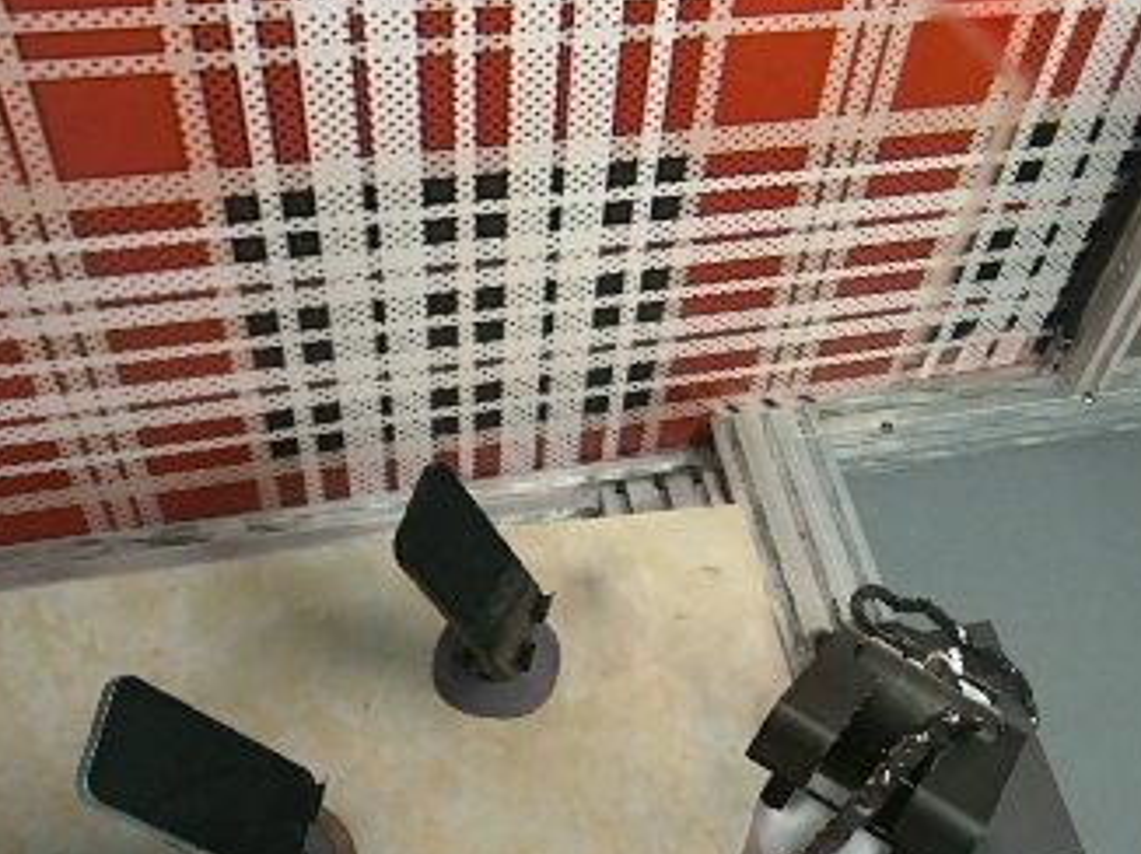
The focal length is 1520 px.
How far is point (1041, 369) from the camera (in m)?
1.261
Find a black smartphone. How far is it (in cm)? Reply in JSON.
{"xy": [463, 565], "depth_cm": 90.2}
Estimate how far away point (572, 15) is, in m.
0.816
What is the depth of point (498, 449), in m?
1.133
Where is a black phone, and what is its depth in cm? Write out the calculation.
Position in the image: (127, 761)
Edge pixels: (173, 843), (227, 725)
Size in pixels = √((227 - 173)² + (843 - 725)²) = 130 px
Real size ≈ 7.2 cm
Distance = focal length × real size / size in pixels = 1520 × 7.2 / 130 = 84.2 cm
